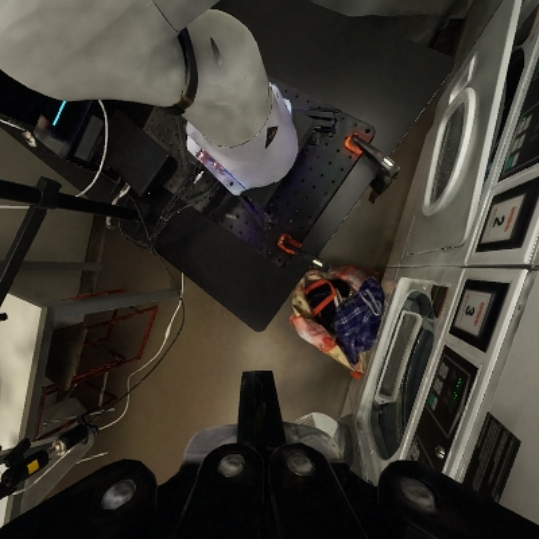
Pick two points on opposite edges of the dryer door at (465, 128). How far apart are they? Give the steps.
Real size ≈ 58.1 cm
Edges: (441, 247), (487, 25)
Size in the image = √((487 − 441)² + (247 − 25)²) = 227 px
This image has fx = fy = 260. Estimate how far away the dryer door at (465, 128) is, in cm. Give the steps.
Distance from the camera = focal length × real size / size in the image = 260 × 58.1 / 227 = 66.5 cm
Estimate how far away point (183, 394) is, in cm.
182.3
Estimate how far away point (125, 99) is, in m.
0.231
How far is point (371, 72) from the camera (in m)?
0.477
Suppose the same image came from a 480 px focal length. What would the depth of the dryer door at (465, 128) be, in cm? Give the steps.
Distance from the camera = focal length × real size / size in the image = 480 × 58.1 / 227 = 122.9 cm
